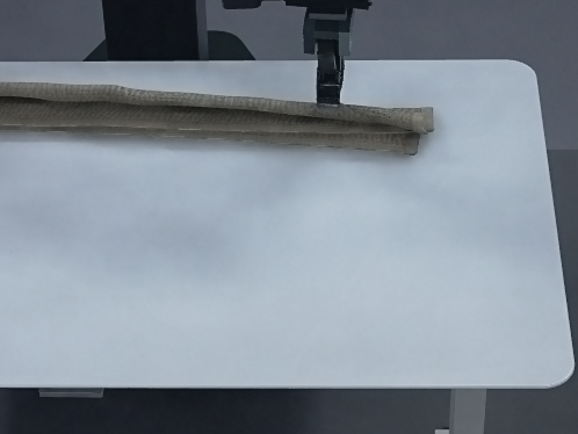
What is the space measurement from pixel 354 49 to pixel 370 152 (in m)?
1.513

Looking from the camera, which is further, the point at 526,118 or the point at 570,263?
the point at 570,263

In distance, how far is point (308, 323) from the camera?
2117 mm

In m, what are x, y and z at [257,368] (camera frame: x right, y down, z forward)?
(-0.035, 0.167, 2.065)

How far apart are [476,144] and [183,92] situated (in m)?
0.392

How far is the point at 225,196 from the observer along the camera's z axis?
7.503 ft

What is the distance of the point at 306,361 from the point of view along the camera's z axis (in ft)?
6.795

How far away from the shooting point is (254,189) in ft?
7.532

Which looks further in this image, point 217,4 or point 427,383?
point 217,4

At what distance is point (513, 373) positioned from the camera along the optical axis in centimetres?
205.2

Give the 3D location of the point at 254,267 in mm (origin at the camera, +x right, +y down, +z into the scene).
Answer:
(-40, 59, 2189)

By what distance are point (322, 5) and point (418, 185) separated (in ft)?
0.905

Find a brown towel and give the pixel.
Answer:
(201, 116)

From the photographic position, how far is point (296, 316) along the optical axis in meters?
2.126

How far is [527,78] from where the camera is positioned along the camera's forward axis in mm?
2457

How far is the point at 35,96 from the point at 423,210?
1.704ft

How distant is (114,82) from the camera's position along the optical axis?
246.7cm
